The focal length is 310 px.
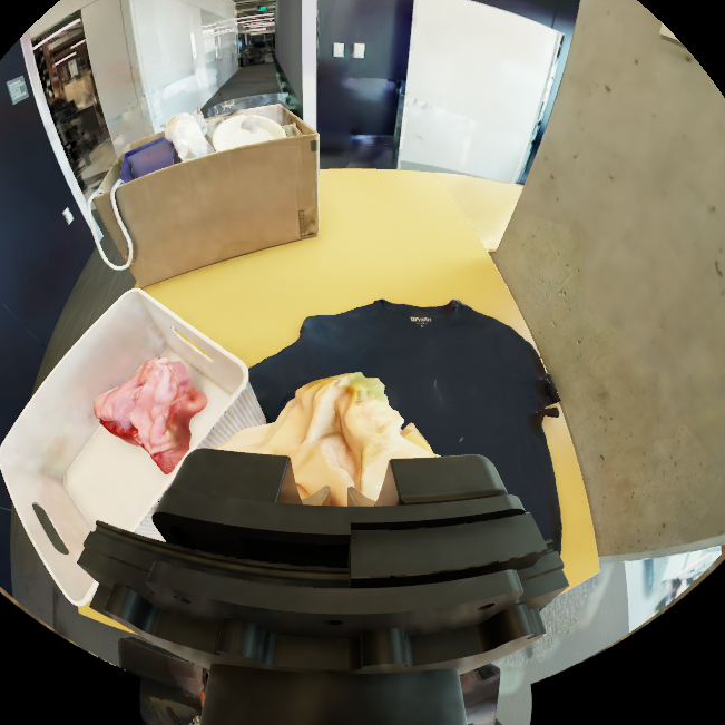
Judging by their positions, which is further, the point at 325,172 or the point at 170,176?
the point at 325,172

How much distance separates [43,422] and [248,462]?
55.4 centimetres

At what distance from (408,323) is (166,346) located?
469mm

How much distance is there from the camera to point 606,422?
40.4 cm

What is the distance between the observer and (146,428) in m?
0.36

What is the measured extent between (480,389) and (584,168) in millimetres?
441

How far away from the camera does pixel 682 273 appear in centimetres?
23.7

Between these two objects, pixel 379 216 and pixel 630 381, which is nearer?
pixel 630 381

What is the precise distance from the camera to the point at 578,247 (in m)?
0.43

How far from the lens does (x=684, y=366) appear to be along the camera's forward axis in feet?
0.82

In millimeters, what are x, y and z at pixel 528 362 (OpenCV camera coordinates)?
(332, 3, 562)

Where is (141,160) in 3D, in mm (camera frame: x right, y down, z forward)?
(-559, -508, 527)

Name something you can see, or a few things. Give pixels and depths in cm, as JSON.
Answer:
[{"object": "white bag", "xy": [183, 136], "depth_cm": 43.8}, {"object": "container", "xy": [155, 158], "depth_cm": 54.2}, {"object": "pink cloth", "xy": [133, 413], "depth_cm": 37.1}, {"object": "brown cardboard box", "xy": [198, 198], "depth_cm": 49.6}]

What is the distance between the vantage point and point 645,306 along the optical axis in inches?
12.28

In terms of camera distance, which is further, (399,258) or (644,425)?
(399,258)

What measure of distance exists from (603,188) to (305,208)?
0.60 metres

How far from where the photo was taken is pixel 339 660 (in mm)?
31

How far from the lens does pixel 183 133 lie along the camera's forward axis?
0.44m
